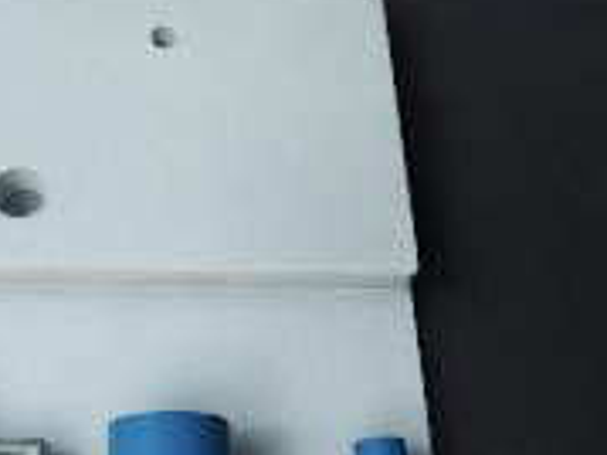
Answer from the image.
Depth comparison between the surface at (89, 96) and the surface at (310, 5): which is farther? -> surface at (310, 5)
in the picture how much farther away the surface at (588, 62) is than the surface at (69, 134)
I need it in millimetres. Just the number. -> 84
How far away does the surface at (330, 327) sit from the point where this was shot in millimetres? Just the number. -> 225
Estimate depth: the surface at (52, 320). I need it in millimetres. Just the number. -> 205
what is distance of the surface at (574, 415) to the camera
I need it in millimetres. Just the number. -> 238
I'm wondering how far the surface at (310, 5) is from the surface at (330, 327). I need it in millimetres. Just the number. -> 111
